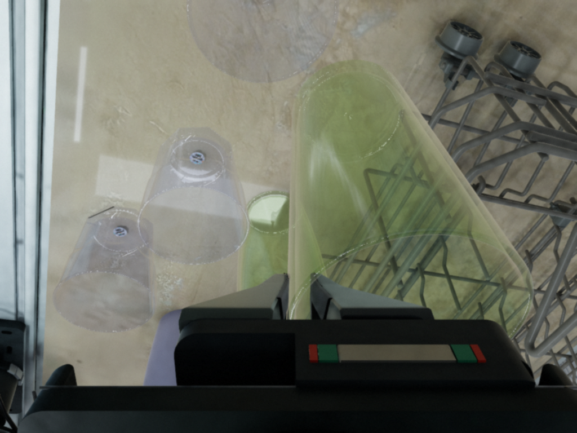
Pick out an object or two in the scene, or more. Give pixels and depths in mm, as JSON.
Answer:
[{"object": "grey wire dish rack", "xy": [510, 83], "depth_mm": 338}, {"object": "clear cup", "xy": [172, 221], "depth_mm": 427}]

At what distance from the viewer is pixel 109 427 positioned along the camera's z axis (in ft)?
0.293

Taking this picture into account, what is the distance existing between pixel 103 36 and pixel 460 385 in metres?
0.359

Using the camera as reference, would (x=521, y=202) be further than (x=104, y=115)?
Yes

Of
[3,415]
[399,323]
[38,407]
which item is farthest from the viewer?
[3,415]

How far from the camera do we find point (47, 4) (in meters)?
0.364

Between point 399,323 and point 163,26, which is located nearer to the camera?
point 399,323

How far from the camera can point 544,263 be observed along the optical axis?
0.603m

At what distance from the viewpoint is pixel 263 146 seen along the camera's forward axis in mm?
451

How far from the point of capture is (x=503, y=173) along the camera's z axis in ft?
1.418

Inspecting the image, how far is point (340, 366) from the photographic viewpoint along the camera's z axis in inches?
3.80

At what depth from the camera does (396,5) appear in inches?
14.87

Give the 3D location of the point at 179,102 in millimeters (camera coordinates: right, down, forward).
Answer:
(-87, -91, 413)

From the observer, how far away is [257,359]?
0.357 feet

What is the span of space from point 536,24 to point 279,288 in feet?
1.174

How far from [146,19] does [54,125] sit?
12.0 centimetres

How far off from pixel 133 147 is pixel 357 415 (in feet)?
1.274

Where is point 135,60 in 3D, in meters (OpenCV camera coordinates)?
(-0.114, -0.116, 0.386)
